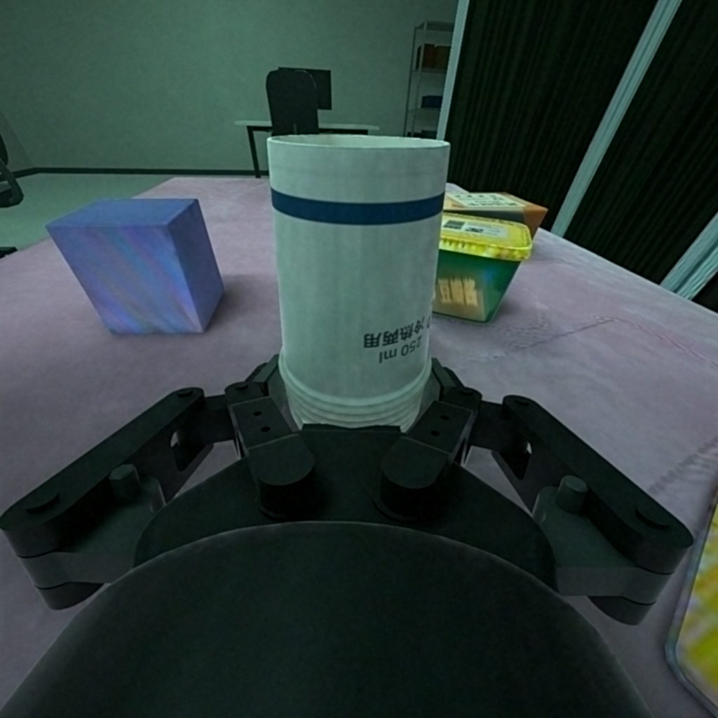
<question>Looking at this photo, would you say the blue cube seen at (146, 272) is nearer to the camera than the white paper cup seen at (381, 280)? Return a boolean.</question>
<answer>false</answer>
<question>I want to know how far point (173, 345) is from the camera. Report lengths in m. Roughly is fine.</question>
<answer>0.20 m</answer>
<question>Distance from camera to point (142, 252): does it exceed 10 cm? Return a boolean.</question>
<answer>true</answer>
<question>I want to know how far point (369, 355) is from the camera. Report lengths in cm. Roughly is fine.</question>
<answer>10 cm</answer>
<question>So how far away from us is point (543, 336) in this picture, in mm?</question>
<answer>225 mm</answer>
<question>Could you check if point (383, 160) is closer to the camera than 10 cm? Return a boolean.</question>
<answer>true</answer>
